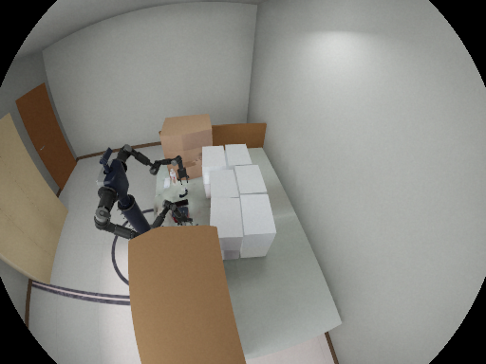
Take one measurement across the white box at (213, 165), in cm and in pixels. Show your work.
Physical span ~ 21.4 cm
Opposite edges: (202, 165), (225, 165)
Span in pixels = 225 - 202 = 23 px
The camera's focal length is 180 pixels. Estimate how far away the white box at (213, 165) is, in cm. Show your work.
Distance from the camera = focal length * physical span / span in pixels = 180 * 21.4 / 23 = 167.5 cm
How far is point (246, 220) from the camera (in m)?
1.234
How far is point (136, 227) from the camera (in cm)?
156.6
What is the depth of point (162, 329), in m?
0.557
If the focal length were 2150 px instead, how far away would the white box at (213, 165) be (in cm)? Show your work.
Distance from the camera = focal length * physical span / span in pixels = 2150 * 21.4 / 23 = 2000.4 cm
